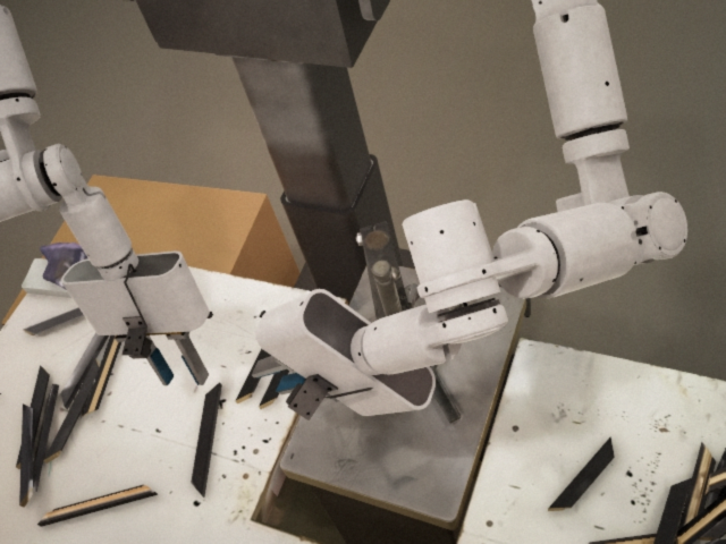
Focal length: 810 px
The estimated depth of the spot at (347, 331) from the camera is 74.1 cm.
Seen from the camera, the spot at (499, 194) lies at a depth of 244.1 cm.
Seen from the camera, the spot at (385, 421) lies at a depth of 108.4 cm.
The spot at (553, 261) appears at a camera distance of 66.6 cm.
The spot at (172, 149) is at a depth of 283.6 cm.
